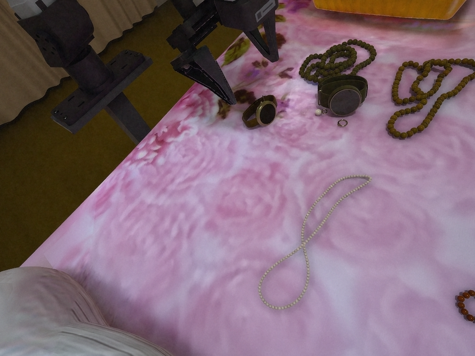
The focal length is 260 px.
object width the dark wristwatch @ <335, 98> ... 6 cm
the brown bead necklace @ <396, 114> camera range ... 32 cm
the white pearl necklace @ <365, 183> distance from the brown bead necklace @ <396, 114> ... 11 cm
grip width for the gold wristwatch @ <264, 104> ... 5 cm
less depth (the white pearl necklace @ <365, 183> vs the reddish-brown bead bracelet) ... the reddish-brown bead bracelet
